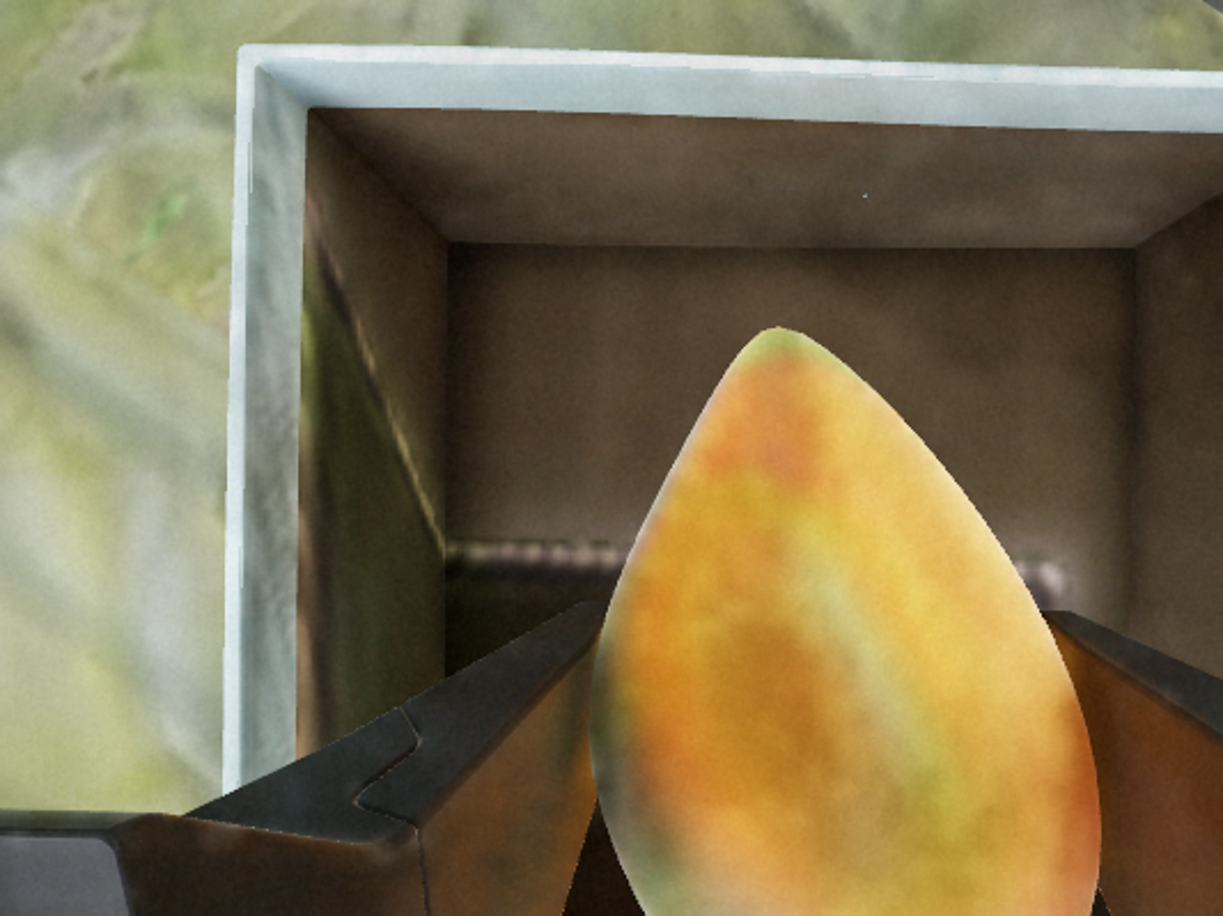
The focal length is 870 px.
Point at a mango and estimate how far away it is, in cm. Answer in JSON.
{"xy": [785, 749], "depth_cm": 7.3}
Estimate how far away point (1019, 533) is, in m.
0.177
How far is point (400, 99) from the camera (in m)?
0.119
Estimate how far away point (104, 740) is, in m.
0.182
